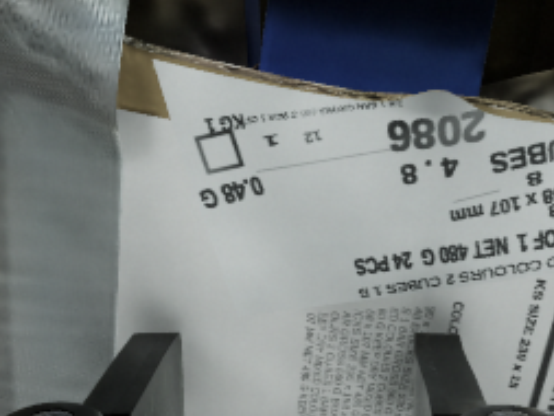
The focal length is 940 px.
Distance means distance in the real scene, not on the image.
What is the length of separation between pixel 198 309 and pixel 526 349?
2.08 inches

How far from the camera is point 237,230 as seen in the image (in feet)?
0.47

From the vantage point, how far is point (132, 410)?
0.12m

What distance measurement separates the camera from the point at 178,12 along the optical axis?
0.763 feet

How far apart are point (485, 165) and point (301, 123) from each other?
0.03 metres

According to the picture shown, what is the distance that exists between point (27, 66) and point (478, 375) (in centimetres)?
8.4

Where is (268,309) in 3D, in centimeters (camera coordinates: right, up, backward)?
(-0.1, -1.6, -14.9)

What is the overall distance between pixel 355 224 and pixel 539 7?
14.4 cm

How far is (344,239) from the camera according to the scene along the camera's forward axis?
0.463 feet

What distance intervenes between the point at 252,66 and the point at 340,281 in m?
0.11

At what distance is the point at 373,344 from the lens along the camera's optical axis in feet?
0.49

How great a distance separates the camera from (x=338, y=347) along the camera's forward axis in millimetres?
152

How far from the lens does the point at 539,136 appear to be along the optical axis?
5.08 inches

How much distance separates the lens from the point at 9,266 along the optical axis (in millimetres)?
148

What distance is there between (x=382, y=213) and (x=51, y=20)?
2.10 inches

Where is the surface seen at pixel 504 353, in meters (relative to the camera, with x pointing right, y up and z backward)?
(0.037, -0.023, -0.149)

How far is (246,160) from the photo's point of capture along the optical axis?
13.6cm

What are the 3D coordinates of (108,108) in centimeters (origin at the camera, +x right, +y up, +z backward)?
(-2.2, 1.3, -12.6)
